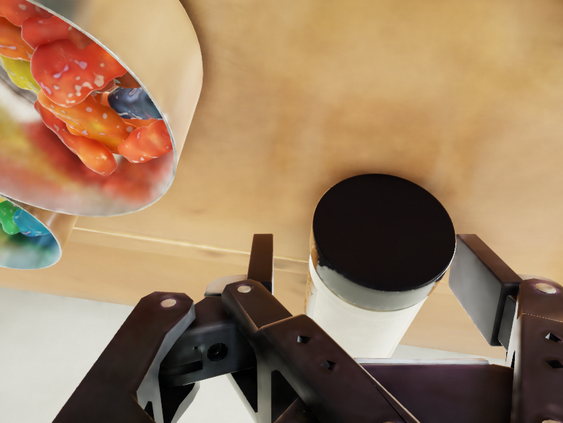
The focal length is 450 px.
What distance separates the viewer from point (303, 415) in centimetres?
8.1

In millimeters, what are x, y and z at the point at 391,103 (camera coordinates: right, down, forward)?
(32, -31, 130)

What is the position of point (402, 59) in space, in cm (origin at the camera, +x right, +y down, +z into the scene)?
(3.2, -4.0, 11.8)

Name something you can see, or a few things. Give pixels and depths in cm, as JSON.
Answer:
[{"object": "orange jelly sweet", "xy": [92, 112], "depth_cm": 12.3}]

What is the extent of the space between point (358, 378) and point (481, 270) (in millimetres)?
76

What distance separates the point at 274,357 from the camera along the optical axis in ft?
0.301

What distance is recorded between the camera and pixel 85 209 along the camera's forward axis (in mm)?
135

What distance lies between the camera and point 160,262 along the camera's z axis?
22.7 cm

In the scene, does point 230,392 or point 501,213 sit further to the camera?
point 230,392

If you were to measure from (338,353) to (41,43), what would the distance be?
4.07 inches

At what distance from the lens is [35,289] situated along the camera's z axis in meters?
0.276

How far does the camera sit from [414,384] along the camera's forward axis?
0.290 feet

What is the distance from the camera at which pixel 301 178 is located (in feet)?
0.530

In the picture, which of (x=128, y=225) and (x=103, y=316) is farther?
(x=103, y=316)

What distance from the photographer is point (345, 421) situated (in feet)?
0.237

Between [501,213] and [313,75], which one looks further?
[501,213]

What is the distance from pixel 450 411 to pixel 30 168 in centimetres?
13.0

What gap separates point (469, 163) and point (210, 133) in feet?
0.278
